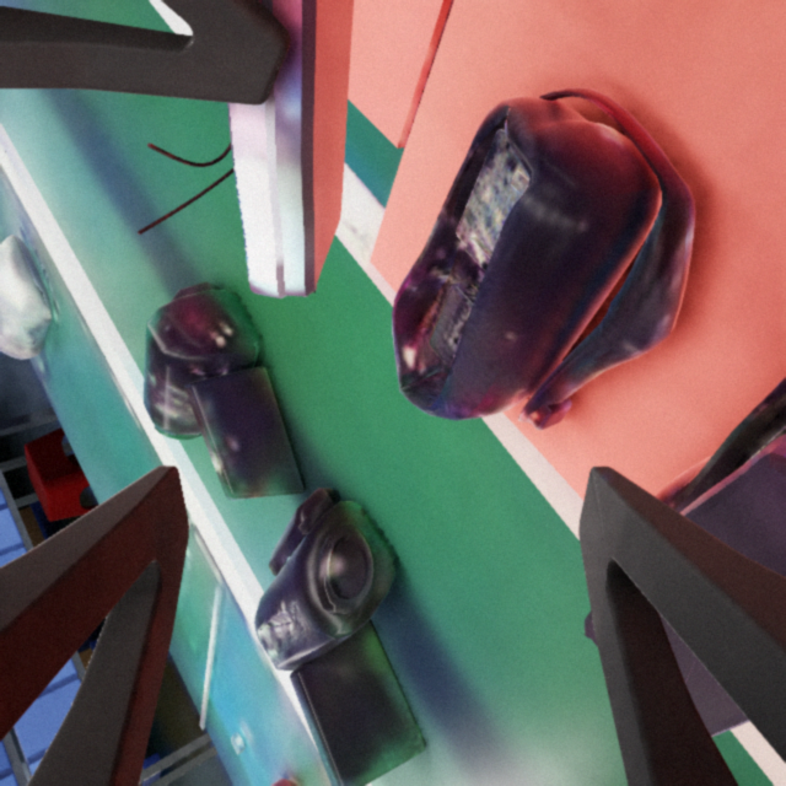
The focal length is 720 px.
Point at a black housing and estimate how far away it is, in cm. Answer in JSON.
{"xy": [500, 337], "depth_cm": 21.5}
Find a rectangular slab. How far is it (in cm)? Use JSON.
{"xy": [302, 205], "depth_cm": 15.7}
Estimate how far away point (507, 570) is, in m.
0.339
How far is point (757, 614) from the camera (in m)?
0.068
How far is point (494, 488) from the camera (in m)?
0.330
